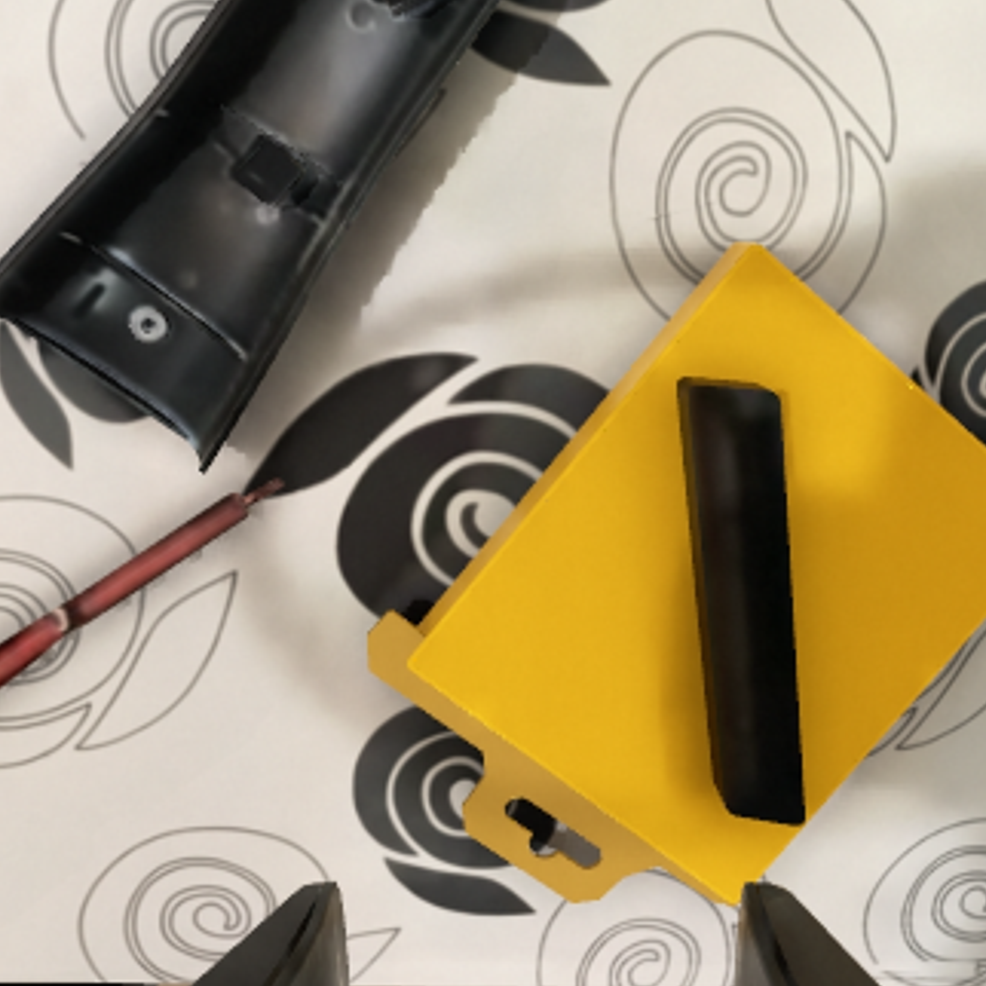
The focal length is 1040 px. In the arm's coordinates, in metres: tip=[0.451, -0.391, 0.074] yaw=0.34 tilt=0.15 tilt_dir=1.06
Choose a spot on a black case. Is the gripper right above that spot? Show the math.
Black case: pixel (754, 580)
Where the gripper would land: (475, 499)
Gap right in the image ~ 0.060 m
Gap up in the image ~ -0.014 m
Image right, in the arm's axes = (cos(yaw), sin(yaw)) = (cos(0.34), sin(0.34)) = (0.943, 0.333)
Image up, in the arm's axes = (-sin(yaw), cos(yaw)) = (-0.333, 0.943)
Move = gap right * image right + gap up * image up = 0.060 * (0.943, 0.333) + (-0.014) * (-0.333, 0.943) = (0.061, 0.007) m
New position = tip + move = (0.451, -0.391) + (0.061, 0.007) = (0.512, -0.384) m
Distance to move = sqrt(0.061**2 + 0.007**2) = 0.061 m
Lined up (within 0.02 m)? 0.061 >= 0.02, so no
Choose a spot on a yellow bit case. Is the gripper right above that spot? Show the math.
Yellow bit case: pixel (874, 488)
Where the gripper would land: (475, 499)
Gap right in the image ~ 0.090 m
Gap up in the image ~ 0.003 m
Image right, in the arm's axes = (cos(yaw), sin(yaw)) = (cos(0.34), sin(0.34)) = (0.943, 0.333)
Image up, in the arm's axes = (-sin(yaw), cos(yaw)) = (-0.333, 0.943)
Move = gap right * image right + gap up * image up = 0.090 * (0.943, 0.333) + 0.003 * (-0.333, 0.943) = (0.084, 0.033) m
New position = tip + move = (0.451, -0.391) + (0.084, 0.033) = (0.535, -0.358) m
Distance to move = sqrt(0.084**2 + 0.033**2) = 0.090 m
Lined up (within 0.02 m)? 0.090 >= 0.02, so no
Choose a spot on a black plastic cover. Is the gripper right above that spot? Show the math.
Black plastic cover: pixel (169, 301)
Where the gripper would land: (475, 499)
Gap right in the image ~ -0.062 m
Gap up in the image ~ 0.046 m
Image right, in the arm's axes = (cos(yaw), sin(yaw)) = (cos(0.34), sin(0.34)) = (0.943, 0.333)
Image up, in the arm's axes = (-sin(yaw), cos(yaw)) = (-0.333, 0.943)
Move = gap right * image right + gap up * image up = -0.062 * (0.943, 0.333) + 0.046 * (-0.333, 0.943) = (-0.074, 0.023) m
New position = tip + move = (0.451, -0.391) + (-0.074, 0.023) = (0.377, -0.368) m
Distance to move = sqrt((-0.074)**2 + 0.023**2) = 0.077 m
Lined up (within 0.02 m)? 0.077 >= 0.02, so no
